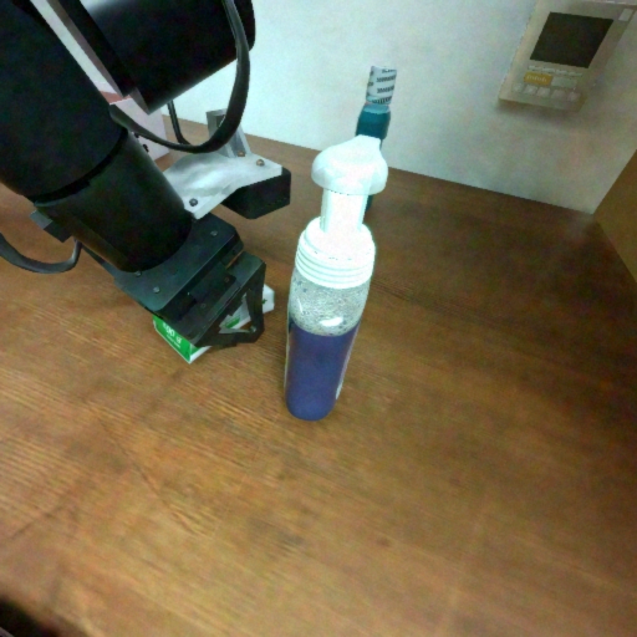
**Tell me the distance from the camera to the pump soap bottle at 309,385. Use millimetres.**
201 millimetres

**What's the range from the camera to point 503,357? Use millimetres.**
296 millimetres

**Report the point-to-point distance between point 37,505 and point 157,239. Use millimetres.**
161 millimetres

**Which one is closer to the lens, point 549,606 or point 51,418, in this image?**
point 549,606

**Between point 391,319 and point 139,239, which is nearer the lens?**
point 139,239

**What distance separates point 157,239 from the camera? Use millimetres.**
173 millimetres

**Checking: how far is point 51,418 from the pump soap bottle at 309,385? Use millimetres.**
173 millimetres

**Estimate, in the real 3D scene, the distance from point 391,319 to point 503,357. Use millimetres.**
107 millimetres

